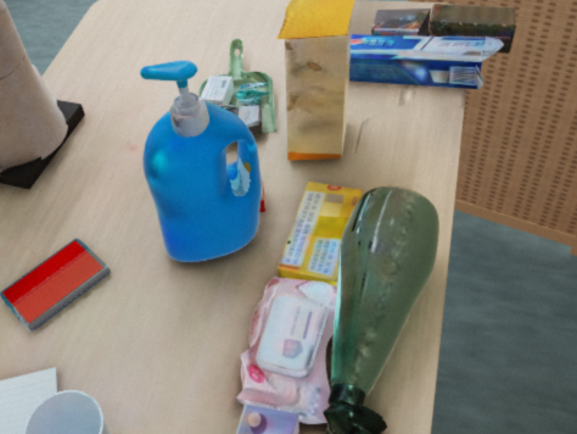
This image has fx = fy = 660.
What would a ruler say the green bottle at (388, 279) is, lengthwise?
225 millimetres
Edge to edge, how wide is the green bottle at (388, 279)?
87 millimetres
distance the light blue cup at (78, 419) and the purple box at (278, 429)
196 millimetres
